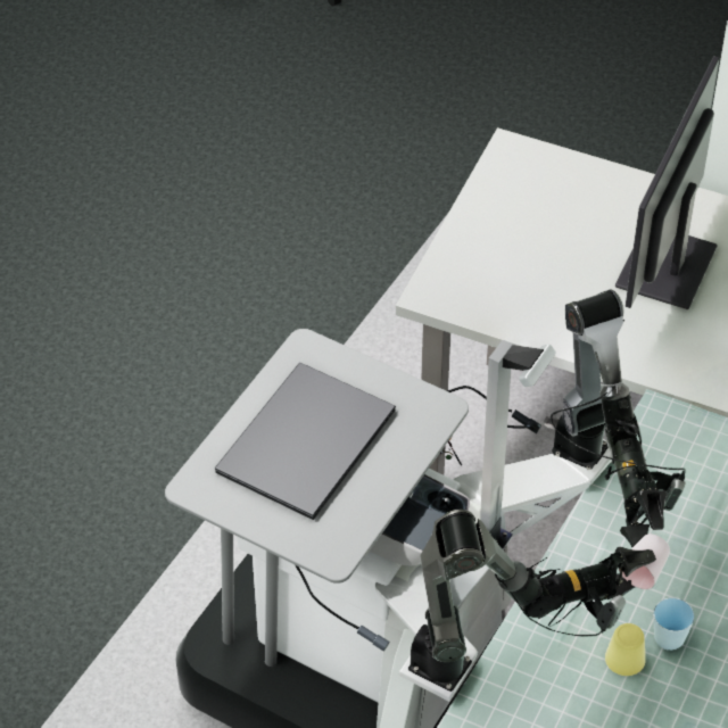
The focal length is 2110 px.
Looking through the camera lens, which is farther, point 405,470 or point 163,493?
point 163,493

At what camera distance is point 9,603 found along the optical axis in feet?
16.209

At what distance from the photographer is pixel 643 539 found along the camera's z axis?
12.741 feet

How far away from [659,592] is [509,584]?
19.20 inches

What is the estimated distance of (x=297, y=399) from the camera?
4267mm

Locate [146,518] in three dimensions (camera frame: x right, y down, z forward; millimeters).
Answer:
(-527, 373, 5101)

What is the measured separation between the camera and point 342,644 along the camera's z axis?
4.440 metres

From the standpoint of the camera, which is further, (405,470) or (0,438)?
(0,438)

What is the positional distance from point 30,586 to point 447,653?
149.2 cm

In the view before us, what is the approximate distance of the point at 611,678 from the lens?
155.81 inches

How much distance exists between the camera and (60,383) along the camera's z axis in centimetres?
537.6

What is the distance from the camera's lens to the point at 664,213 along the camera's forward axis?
4298 millimetres

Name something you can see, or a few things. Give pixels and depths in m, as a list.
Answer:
- yellow cup (628,648): 3.907 m
- laptop (329,425): 4.223 m
- monitor (668,241): 4.446 m
- blue cup (666,622): 4.021 m
- pink cup (661,551): 3.864 m

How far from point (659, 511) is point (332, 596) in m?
0.779

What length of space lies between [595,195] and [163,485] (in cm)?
128.1

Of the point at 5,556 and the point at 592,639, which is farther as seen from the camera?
the point at 5,556

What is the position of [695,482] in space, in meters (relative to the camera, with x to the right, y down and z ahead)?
(0.669, 0.240, 4.256)

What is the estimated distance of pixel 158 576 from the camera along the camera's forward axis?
4991 mm
